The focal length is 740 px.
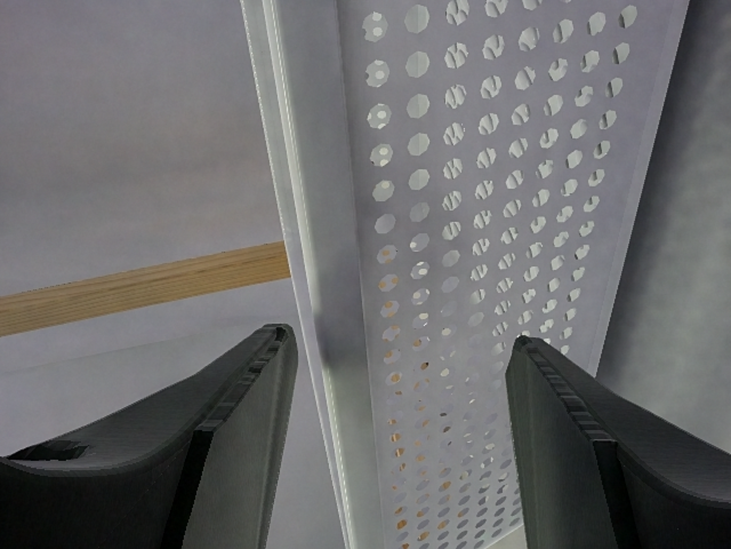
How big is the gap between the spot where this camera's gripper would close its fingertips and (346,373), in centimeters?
1.8

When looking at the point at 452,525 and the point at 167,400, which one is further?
the point at 452,525

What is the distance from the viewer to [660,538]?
0.075m

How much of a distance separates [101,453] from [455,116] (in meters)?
0.090

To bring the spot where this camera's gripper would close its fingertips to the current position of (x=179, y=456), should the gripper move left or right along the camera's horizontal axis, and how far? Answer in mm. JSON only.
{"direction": "left", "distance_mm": 29}

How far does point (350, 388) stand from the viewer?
15.6 cm

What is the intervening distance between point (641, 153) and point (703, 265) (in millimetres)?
29

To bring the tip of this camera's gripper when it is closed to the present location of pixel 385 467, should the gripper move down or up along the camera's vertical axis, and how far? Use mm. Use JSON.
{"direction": "down", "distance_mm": 44}

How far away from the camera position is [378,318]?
166mm

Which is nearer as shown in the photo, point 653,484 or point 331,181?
point 653,484

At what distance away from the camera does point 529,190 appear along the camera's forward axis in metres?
0.163

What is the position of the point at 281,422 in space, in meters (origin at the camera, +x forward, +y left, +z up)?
(0.141, 0.016, -0.028)

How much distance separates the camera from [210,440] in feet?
0.292

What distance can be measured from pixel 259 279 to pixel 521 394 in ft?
2.029

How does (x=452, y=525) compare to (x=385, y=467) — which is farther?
(x=452, y=525)

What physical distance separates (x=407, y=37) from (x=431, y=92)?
0.50 inches

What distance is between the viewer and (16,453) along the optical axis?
79 millimetres

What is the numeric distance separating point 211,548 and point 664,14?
0.130m

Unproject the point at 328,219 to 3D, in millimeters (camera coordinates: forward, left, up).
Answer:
(124, 6, 9)

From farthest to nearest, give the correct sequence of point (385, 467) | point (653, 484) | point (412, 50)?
point (385, 467) > point (412, 50) > point (653, 484)

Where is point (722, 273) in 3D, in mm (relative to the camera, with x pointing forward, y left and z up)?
(164, -79, 0)

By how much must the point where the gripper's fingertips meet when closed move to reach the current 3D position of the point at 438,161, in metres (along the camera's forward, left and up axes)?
(0.000, -0.006, 0.032)

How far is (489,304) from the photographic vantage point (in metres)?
0.183

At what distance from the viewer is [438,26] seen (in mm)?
125

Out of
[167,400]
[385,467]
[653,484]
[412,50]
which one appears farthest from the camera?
[385,467]

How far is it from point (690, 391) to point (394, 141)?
106 millimetres

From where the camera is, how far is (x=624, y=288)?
213 mm
